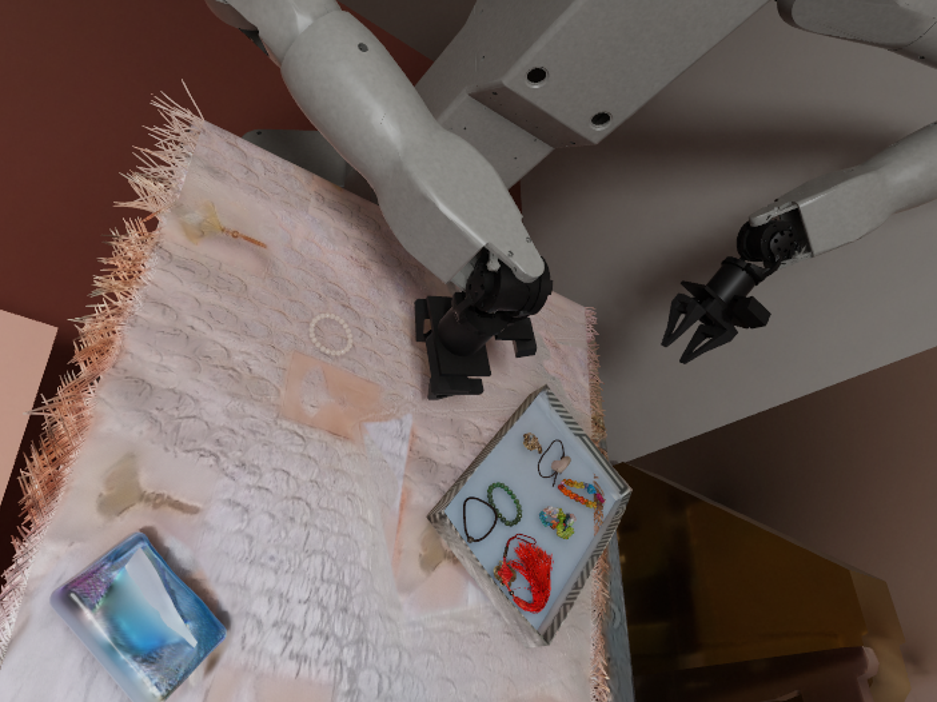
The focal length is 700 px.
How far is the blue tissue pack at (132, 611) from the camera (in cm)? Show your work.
Physical size ≈ 13.4 cm
Edges: (90, 562), (188, 676)
Size in the image = √((188 − 90)² + (676 − 562)²) = 150 px
Distance = focal length × physical size ÷ size in the image = 700 × 13.4 ÷ 150 = 62.5 cm
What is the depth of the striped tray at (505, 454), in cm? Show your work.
Physical size ≈ 24.0 cm
Edges: (482, 449), (587, 578)
Size in the image = √((587 − 482)² + (578 − 449)²) = 166 px
Distance = focal length × physical size ÷ size in the image = 700 × 24.0 ÷ 166 = 101.2 cm
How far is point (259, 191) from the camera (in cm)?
96.8
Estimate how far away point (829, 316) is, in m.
1.542
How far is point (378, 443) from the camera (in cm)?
91.6
